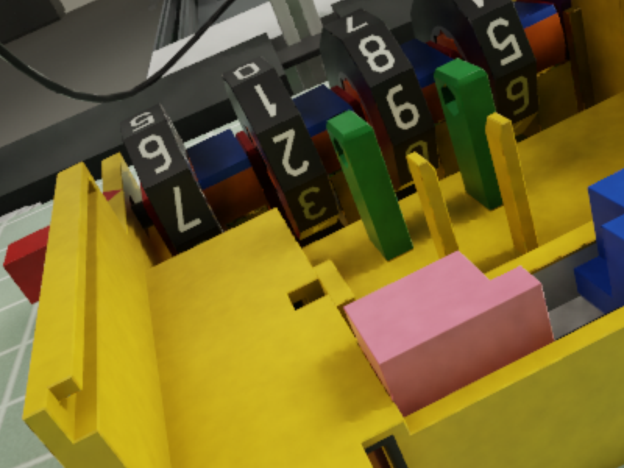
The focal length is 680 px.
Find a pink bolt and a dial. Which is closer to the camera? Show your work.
Pink bolt: at (470, 336), depth ~ 12.6 cm
Dial: at (280, 120), depth ~ 22.2 cm
Compare the depths: 12.6 < 22.2
Closer: pink bolt
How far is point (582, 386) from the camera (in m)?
0.13
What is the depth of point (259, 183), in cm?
23.7
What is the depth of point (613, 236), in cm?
12.8
